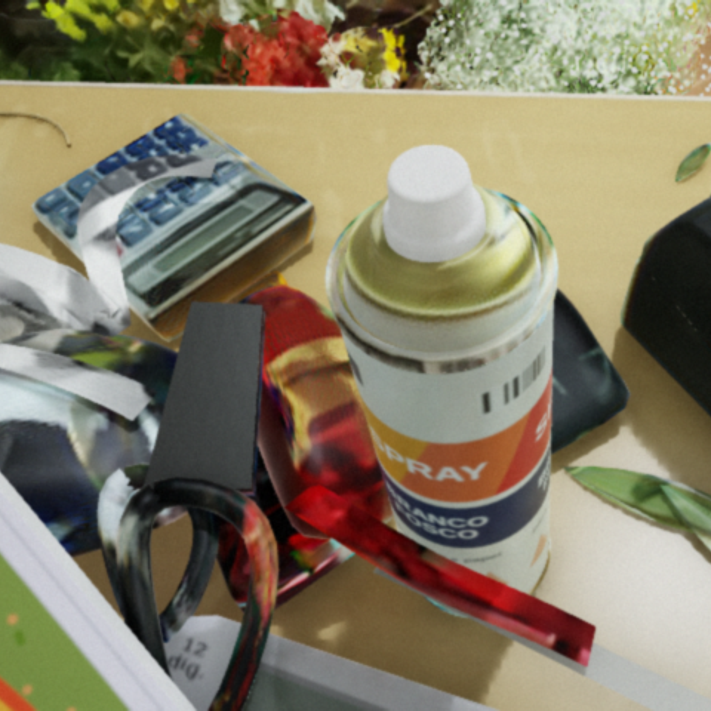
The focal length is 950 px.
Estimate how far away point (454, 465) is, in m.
0.273
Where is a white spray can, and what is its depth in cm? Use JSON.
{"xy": [448, 348], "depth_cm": 23.3}
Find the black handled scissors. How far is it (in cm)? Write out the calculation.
Pixel: (211, 356)
Endpoints: (97, 512), (256, 503)
Size in the image = sqrt((256 - 97)^2 + (512 - 503)^2) = 159 px
Real size: about 6.0 cm
Depth = focal length * real size / size in the image = 950 * 6.0 / 159 = 35.8 cm
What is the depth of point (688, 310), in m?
0.388
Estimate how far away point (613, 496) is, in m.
0.396
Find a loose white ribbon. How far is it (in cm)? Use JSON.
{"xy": [74, 296], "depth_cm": 42.3}
